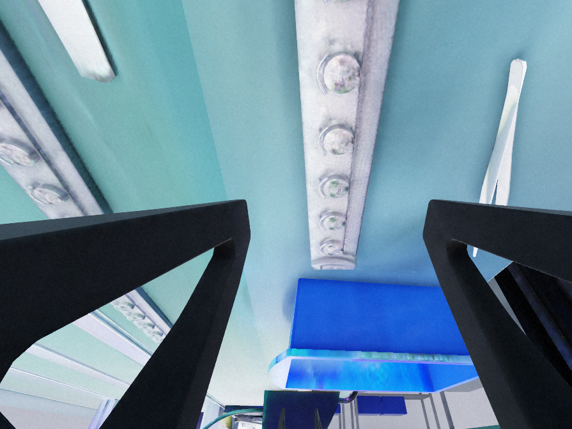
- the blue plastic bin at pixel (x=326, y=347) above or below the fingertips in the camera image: below
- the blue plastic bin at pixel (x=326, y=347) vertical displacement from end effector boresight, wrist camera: 6.3 in down
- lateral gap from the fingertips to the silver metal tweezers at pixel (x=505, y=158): 4.0 in right
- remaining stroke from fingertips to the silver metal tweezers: 2.6 in
